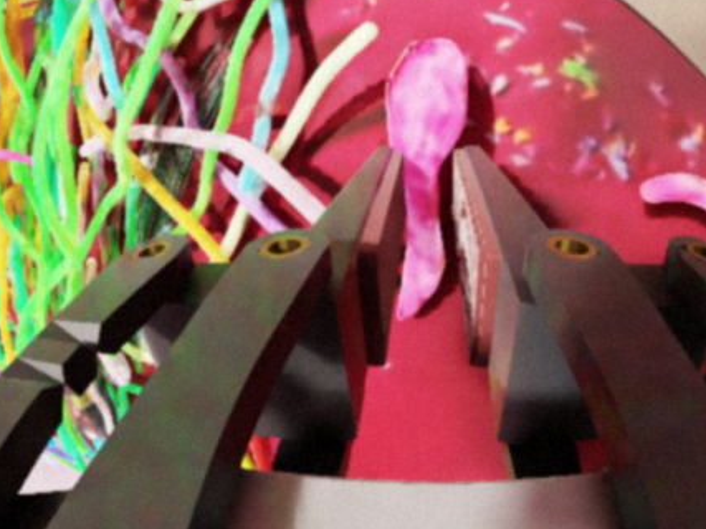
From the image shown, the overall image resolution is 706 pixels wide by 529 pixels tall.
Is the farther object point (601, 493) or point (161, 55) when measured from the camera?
point (161, 55)

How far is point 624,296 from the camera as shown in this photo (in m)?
0.03

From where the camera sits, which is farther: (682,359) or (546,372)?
(546,372)

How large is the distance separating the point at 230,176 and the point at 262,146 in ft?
0.09

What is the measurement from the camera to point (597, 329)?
0.097 ft

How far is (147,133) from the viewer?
0.516 feet

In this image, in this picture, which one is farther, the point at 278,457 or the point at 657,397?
the point at 278,457

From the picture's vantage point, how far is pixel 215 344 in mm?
33

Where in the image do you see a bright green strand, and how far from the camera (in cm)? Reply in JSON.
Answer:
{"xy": [27, 248], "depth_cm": 17.3}

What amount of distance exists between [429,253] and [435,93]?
4.9 centimetres

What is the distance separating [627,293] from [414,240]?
0.316 feet

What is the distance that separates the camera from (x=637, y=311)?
0.03 m

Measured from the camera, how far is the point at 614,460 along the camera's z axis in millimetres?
22

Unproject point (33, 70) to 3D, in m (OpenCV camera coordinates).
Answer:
(-0.167, -0.100, 0.160)

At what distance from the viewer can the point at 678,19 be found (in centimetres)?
9.2

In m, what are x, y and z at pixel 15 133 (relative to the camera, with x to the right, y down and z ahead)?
(-0.177, -0.070, 0.165)

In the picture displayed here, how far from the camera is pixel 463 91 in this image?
0.364 ft

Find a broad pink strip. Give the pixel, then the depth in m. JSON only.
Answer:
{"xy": [429, 138], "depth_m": 0.113}

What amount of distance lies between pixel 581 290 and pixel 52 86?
0.19 metres
